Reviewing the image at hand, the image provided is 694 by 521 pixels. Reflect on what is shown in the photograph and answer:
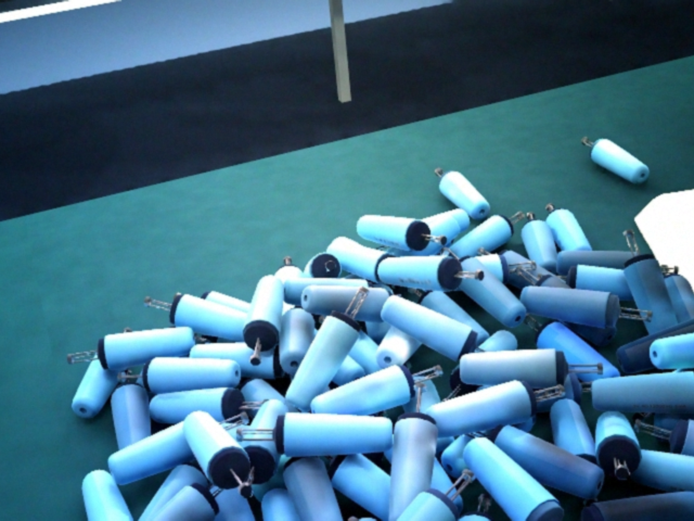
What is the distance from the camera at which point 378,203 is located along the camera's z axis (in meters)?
1.284

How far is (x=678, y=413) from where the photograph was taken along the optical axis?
0.818 metres

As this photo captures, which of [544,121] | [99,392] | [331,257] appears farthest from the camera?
[544,121]

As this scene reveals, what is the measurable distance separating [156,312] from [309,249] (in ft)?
0.698

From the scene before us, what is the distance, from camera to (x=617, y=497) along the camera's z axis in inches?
30.83

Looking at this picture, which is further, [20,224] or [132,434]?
[20,224]

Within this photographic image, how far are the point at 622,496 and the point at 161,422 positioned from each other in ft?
1.409

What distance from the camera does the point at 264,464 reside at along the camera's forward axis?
0.762 meters

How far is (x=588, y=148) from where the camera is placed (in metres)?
1.377

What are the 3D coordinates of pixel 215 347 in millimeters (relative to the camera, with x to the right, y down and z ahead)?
(-130, 86, 928)

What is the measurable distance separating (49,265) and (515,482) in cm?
73.3

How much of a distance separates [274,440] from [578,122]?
89.2cm

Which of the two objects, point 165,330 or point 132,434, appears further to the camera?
point 165,330

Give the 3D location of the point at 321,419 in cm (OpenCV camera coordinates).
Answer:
(-2.1, 12.8, 75.8)

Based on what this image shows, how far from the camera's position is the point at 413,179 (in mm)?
1339

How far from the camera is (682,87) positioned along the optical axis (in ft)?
5.074

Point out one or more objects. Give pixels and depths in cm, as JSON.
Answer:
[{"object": "light blue tapered cylinder", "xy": [677, 354], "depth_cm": 84.7}]

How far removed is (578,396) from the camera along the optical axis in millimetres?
864
